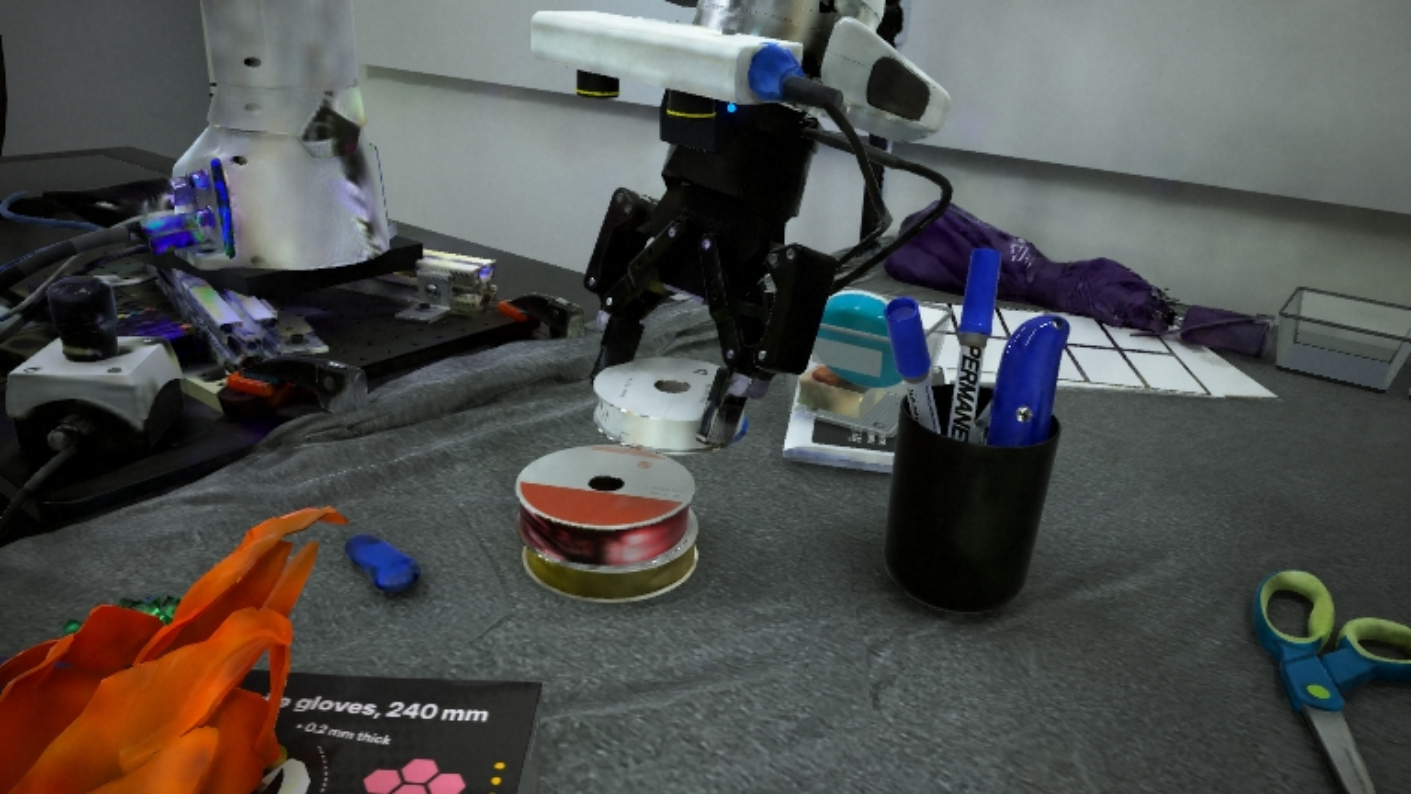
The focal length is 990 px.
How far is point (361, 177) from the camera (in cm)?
83.4
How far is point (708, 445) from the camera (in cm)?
50.1
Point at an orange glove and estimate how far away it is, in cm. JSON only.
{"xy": [171, 741], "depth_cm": 29.2}
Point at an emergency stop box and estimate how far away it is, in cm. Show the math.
Position in the image: (83, 383)
Edges: (94, 277), (94, 451)
Size in the image = 451 − 277 = 174 px
True size ≈ 11.2 cm
Distance = focal length × true size / size in the image = 990 × 11.2 / 174 = 63.7 cm
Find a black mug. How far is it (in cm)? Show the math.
Position in the image: (991, 526)
Edges: (891, 484), (1041, 519)
Size in the image = √((1041 − 891)² + (519 − 484)²) = 154 px
True size ≈ 7.8 cm
Distance = focal length × true size / size in the image = 990 × 7.8 / 154 = 50.1 cm
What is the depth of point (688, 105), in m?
0.414
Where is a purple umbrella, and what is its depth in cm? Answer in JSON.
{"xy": [1024, 267], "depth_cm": 108.4}
